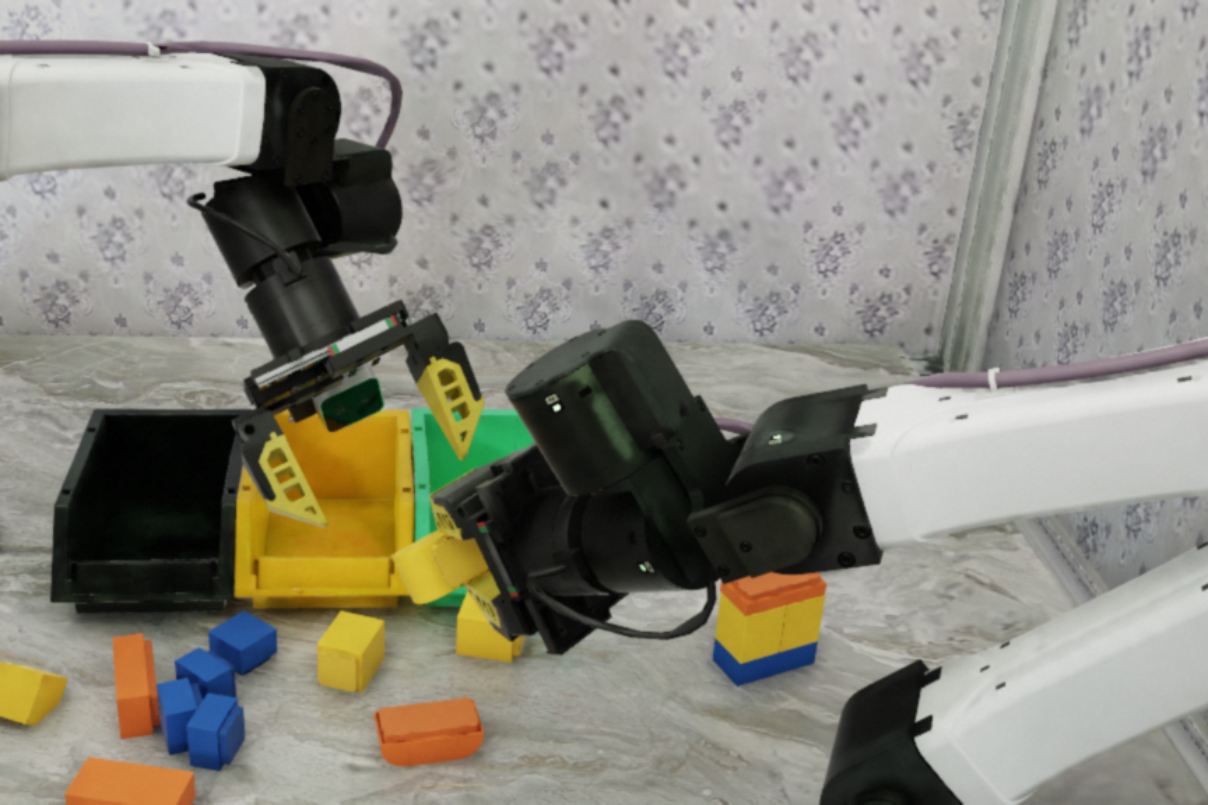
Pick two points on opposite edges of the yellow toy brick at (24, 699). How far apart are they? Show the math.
Real size ≈ 3.4 cm
Edges: (17, 722), (34, 668)
Apparent size = √((34 − 17)² + (722 − 668)²) = 57 px
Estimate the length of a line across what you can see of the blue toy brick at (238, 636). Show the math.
Real size ≈ 3.9 cm
Edges: (223, 623), (268, 660)
Apparent size = √((268 − 223)² + (660 − 623)²) = 58 px
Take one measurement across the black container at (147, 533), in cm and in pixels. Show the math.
Real size ≈ 12.1 cm
Edges: (54, 507), (235, 514)
Apparent size = √((235 − 54)² + (514 − 507)²) = 181 px
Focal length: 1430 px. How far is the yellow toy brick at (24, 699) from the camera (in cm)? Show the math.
Depth = focal length × real size / apparent size = 1430 × 3.4 / 57 = 85.3 cm
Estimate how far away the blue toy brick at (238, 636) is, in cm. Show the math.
Depth = focal length × real size / apparent size = 1430 × 3.9 / 58 = 96.2 cm
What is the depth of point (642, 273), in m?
1.414
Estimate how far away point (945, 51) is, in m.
1.340
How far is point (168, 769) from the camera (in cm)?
82.8
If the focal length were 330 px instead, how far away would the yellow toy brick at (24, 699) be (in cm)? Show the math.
Depth = focal length × real size / apparent size = 330 × 3.4 / 57 = 19.7 cm
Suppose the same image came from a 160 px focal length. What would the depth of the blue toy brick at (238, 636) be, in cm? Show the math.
Depth = focal length × real size / apparent size = 160 × 3.9 / 58 = 10.8 cm
